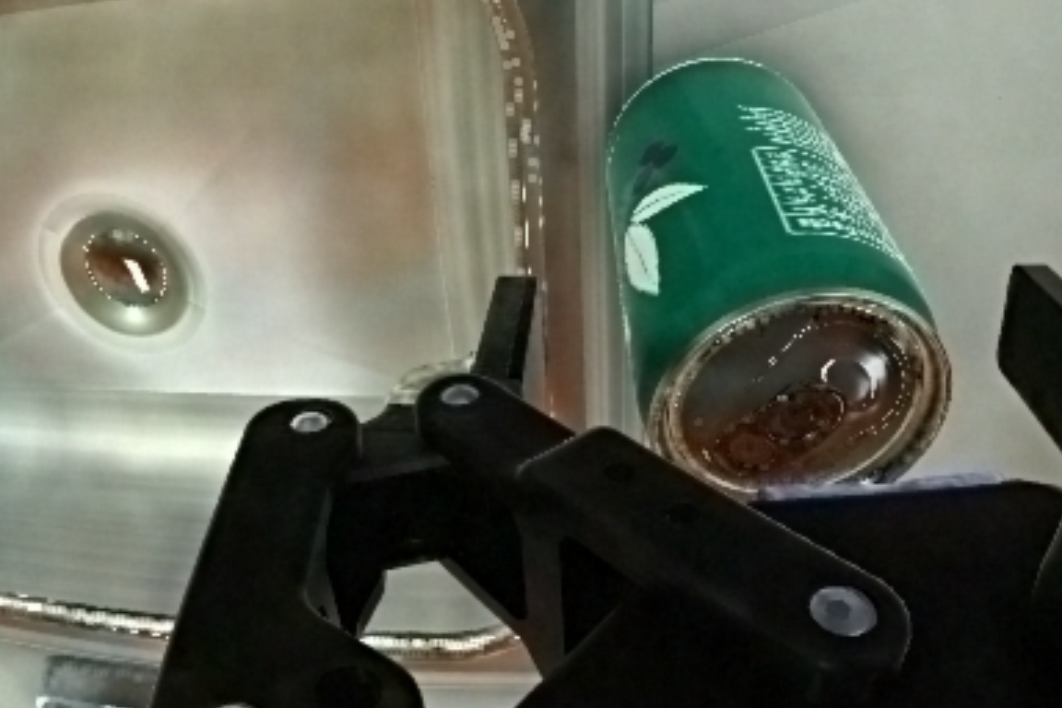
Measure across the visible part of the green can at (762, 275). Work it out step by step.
Actual span ~ 5.3 cm
Edge pixels: (619, 295), (901, 257)
Span in pixels = sqrt((901 - 619)**2 + (295 - 257)**2) = 285 px
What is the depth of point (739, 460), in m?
0.159
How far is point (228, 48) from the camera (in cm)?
33.0
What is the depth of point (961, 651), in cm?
7.2
